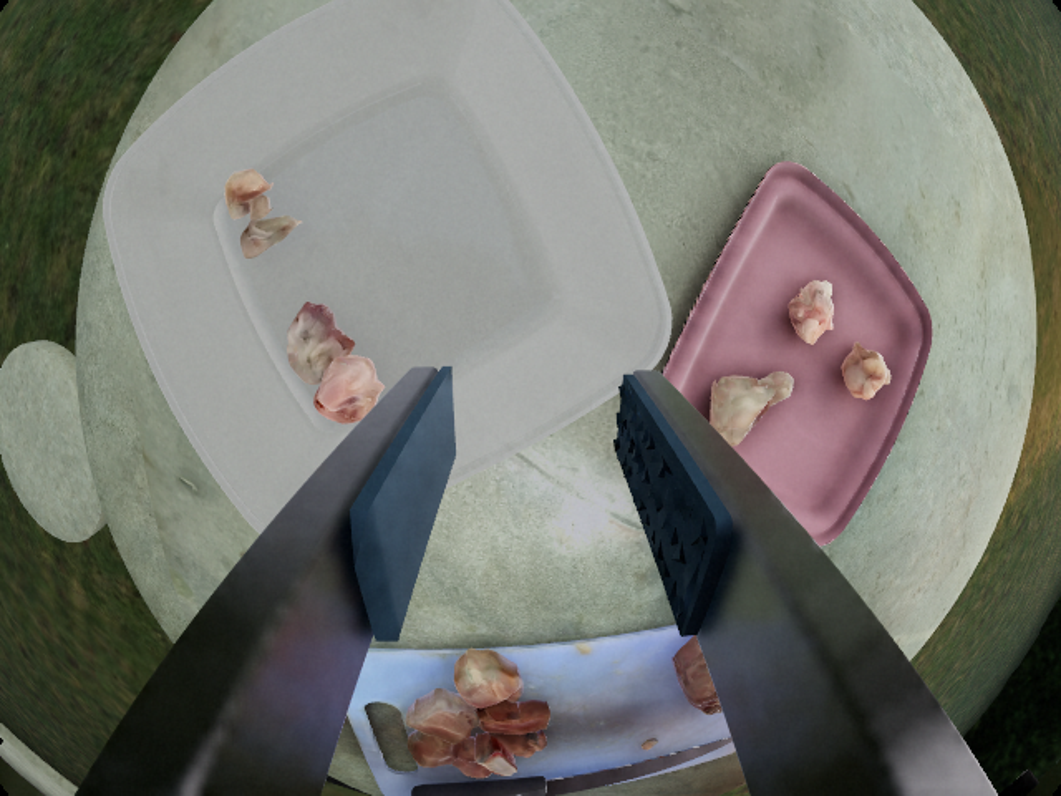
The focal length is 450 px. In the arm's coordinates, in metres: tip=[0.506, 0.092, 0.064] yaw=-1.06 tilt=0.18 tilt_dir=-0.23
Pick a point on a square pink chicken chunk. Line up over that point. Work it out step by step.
Square pink chicken chunk: pixel (458, 720)
Going straight down, the gripper lands at: (505, 359)
Error right in the picture ≈ -0.031 m
Error up in the picture ≈ -0.209 m
Picture right, in the arm's axes = (cos(yaw), sin(yaw)) = (cos(-1.06), sin(-1.06)) = (0.489, -0.872)
Picture up, in the arm's axes = (-sin(yaw), cos(yaw)) = (0.872, 0.489)
Move = error right × picture right + error up × picture up = -0.031 × (0.489, -0.872) + (-0.209) × (0.872, 0.489) = (-0.197, -0.075) m
Goal = tip + move = (0.506, 0.092) + (-0.197, -0.075) = (0.309, 0.017) m
Distance to move = √((-0.197)² + (-0.075)²) = 0.211 m
Lined up before moving (within 0.02 m)? 0.211 ≥ 0.02, so no
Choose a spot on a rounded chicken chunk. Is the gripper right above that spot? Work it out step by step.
Rounded chicken chunk: pixel (486, 687)
Going straight down, the gripper lands at: (505, 359)
Error right in the picture ≈ -0.013 m
Error up in the picture ≈ -0.168 m
Picture right, in the arm's axes = (cos(yaw), sin(yaw)) = (cos(-1.06), sin(-1.06)) = (0.489, -0.872)
Picture up, in the arm's axes = (-sin(yaw), cos(yaw)) = (0.872, 0.489)
Move = error right × picture right + error up × picture up = -0.013 × (0.489, -0.872) + (-0.168) × (0.872, 0.489) = (-0.153, -0.071) m
Goal = tip + move = (0.506, 0.092) + (-0.153, -0.071) = (0.353, 0.021) m
Distance to move = √((-0.153)² + (-0.071)²) = 0.169 m
Lined up (within 0.02 m)? 0.169 ≥ 0.02, so no
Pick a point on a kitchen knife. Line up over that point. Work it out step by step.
Kitchen knife: pixel (514, 783)
Going straight down, the gripper lands at: (505, 359)
Error right in the picture ≈ 0.003 m
Error up in the picture ≈ -0.306 m
Picture right, in the arm's axes = (cos(yaw), sin(yaw)) = (cos(-1.06), sin(-1.06)) = (0.489, -0.872)
Picture up, in the arm's axes = (-sin(yaw), cos(yaw)) = (0.872, 0.489)
Move = error right × picture right + error up × picture up = 0.003 × (0.489, -0.872) + (-0.306) × (0.872, 0.489) = (-0.265, -0.152) m
Goal = tip + move = (0.506, 0.092) + (-0.265, -0.152) = (0.241, -0.060) m
Distance to move = √((-0.265)² + (-0.152)²) = 0.305 m
Lined up before moving (within 0.02 m)? 0.305 ≥ 0.02, so no
